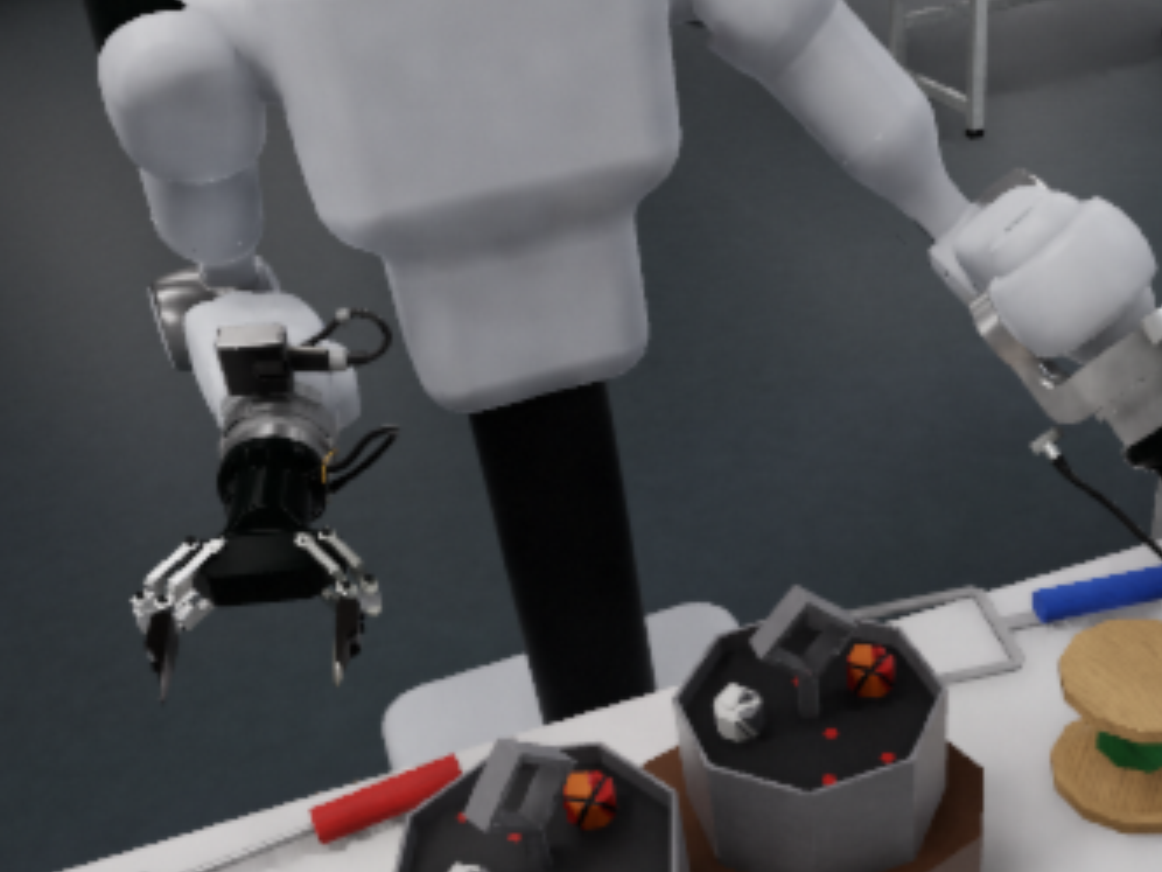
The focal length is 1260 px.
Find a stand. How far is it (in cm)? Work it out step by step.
Position in the image: (1160, 761)
Opposite edges: (1136, 833), (1152, 620)
Apparent span = √((1152 − 1136)² + (833 − 620)²) = 214 px
Actual span ≈ 12.6 cm
Distance = focal length × actual span / apparent span = 1260 × 12.6 / 214 = 74.2 cm
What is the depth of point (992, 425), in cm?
248.7
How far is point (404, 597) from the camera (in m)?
2.21
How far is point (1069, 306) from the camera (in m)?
0.73
